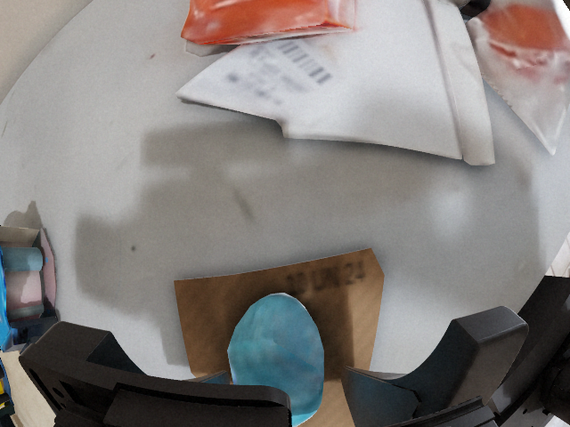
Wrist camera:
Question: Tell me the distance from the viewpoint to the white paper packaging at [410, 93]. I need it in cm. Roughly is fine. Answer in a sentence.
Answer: The camera is separated from the white paper packaging at [410, 93] by 16 centimeters.

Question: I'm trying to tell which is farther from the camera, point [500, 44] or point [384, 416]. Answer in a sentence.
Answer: Seen from the camera, of point [500, 44] and point [384, 416] the further one is point [500, 44].

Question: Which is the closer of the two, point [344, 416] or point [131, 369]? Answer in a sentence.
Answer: Looking at point [344, 416] and point [131, 369], what sits nearer the lens is point [131, 369].

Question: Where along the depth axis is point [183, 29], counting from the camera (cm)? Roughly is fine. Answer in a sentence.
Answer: From the viewpoint of this photo, point [183, 29] is 15 centimeters away.

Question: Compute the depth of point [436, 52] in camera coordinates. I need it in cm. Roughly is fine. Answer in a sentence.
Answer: From where the picture was taken, point [436, 52] is about 16 centimeters away.

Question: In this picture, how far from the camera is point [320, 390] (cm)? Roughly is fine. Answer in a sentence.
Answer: Point [320, 390] is at a depth of 12 centimeters.

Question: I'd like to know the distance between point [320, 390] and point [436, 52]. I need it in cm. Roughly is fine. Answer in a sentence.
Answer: A string stretched from point [320, 390] to point [436, 52] would measure 25 centimeters.

